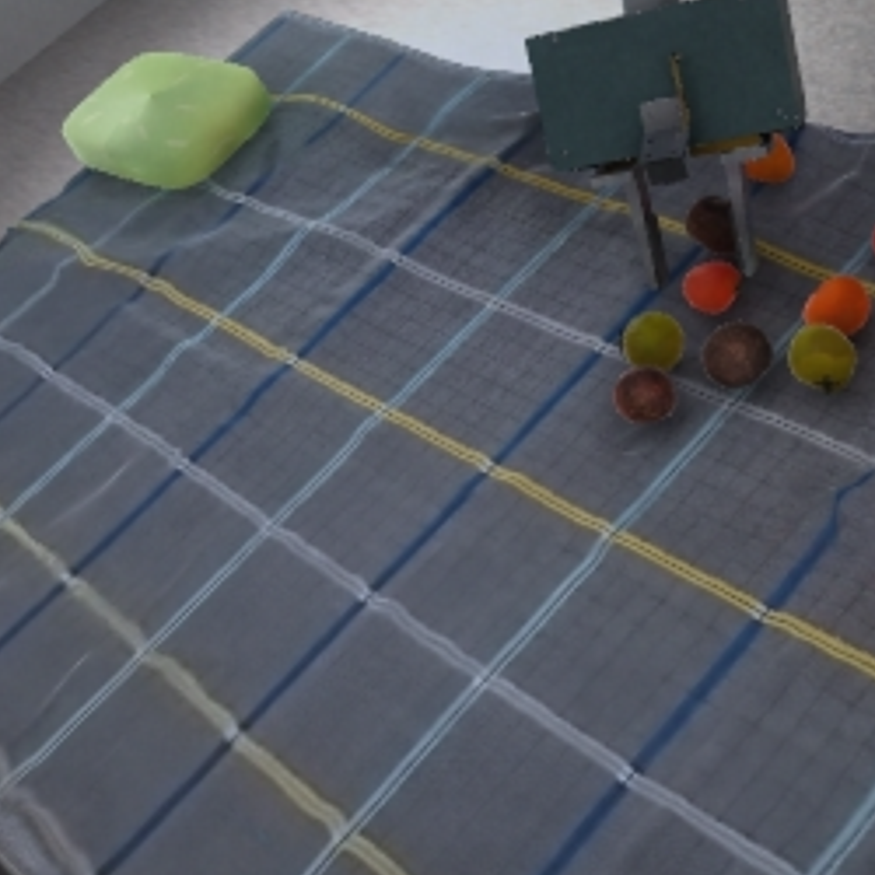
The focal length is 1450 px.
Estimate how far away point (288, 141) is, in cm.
126.5
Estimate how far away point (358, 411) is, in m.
0.977
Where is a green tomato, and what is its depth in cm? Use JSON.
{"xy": [663, 334], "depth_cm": 87.6}
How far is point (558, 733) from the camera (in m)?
0.745
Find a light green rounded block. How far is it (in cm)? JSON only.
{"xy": [145, 103], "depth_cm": 130.8}
